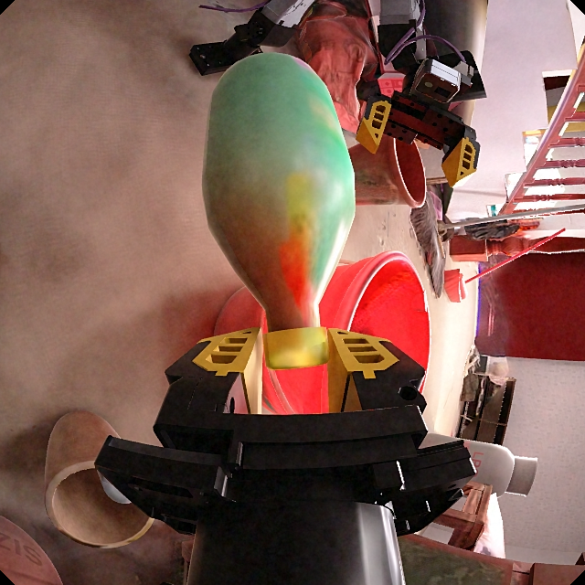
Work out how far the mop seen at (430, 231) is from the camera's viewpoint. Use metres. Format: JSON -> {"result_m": 1.208}
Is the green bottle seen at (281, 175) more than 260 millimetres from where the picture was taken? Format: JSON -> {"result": false}
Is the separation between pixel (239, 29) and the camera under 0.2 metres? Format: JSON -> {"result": false}
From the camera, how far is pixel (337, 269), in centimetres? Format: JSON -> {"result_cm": 36.0}
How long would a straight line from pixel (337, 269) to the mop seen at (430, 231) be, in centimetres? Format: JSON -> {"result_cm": 107.4}
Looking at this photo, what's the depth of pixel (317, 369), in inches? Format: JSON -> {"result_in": 10.1}
